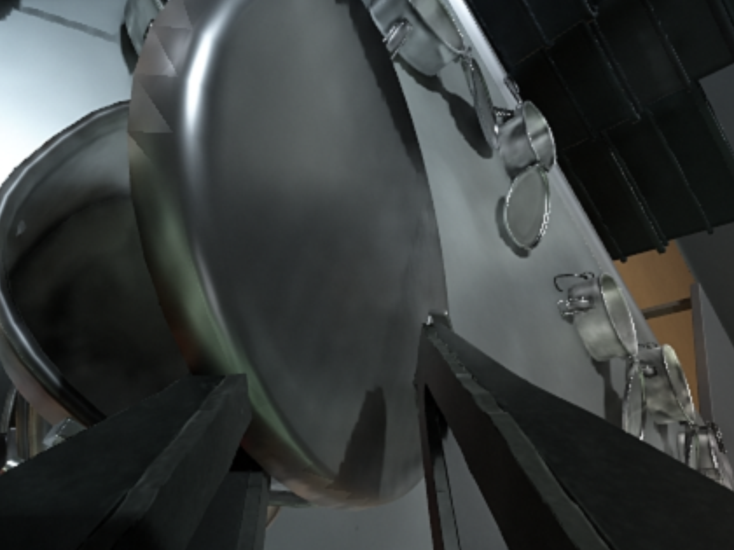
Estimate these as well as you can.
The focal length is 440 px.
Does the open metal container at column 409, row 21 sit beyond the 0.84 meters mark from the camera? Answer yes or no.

No

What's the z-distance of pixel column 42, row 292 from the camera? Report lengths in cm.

15.4 centimeters

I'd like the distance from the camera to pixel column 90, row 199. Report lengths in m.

0.173 meters

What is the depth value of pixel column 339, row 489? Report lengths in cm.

9.2 centimeters

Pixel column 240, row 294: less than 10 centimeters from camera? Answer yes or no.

Yes

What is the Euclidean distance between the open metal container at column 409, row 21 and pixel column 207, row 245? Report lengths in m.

0.709 meters

